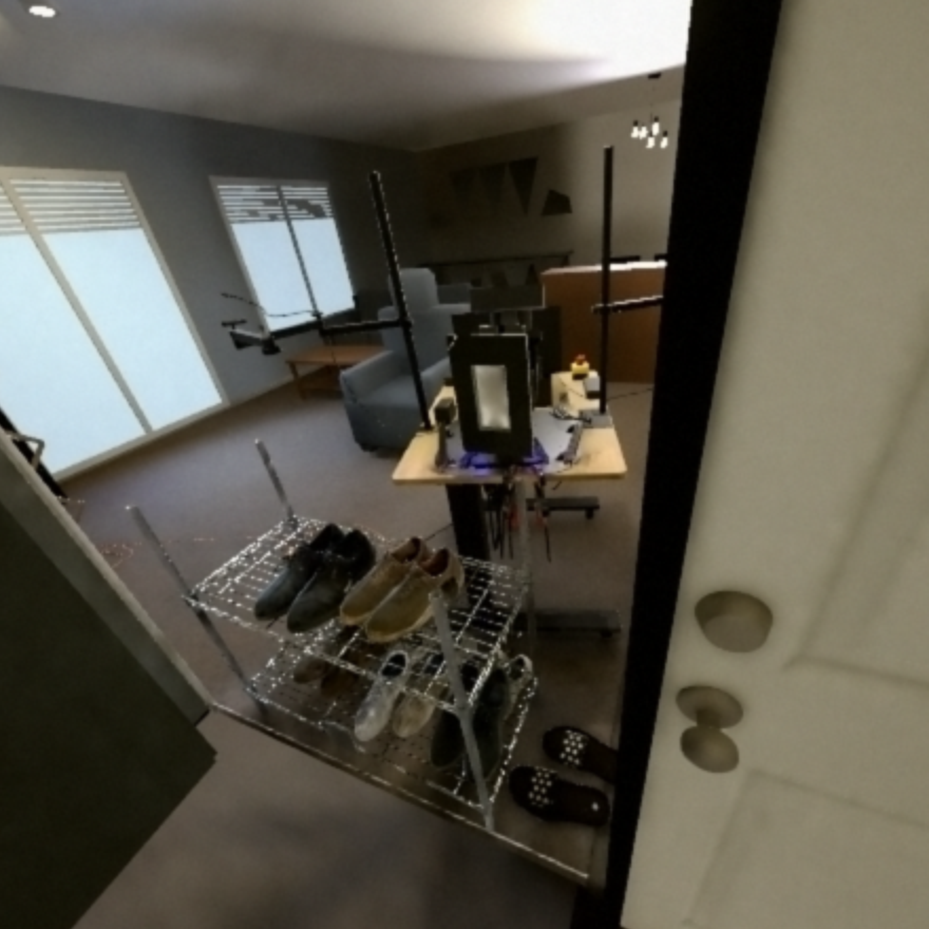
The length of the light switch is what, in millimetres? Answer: 120
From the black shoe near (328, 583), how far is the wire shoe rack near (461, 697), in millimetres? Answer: 467
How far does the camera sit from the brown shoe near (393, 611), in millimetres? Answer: 989
